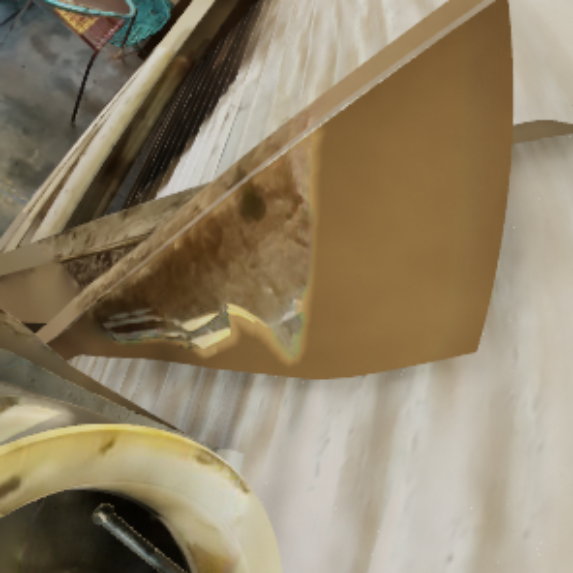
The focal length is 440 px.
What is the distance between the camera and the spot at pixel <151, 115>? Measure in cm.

~103.1 centimetres

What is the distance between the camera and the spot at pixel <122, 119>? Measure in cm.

~94.7 centimetres

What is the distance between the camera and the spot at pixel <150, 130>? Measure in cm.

~103.2 centimetres

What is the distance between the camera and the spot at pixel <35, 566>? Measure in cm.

~7.8 centimetres

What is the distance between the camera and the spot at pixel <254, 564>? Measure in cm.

~9.6 centimetres

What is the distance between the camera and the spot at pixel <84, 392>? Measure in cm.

~25.0 centimetres

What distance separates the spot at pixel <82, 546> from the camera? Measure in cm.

~8.8 centimetres

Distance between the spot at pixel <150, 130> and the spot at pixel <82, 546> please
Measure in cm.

~108.8 centimetres

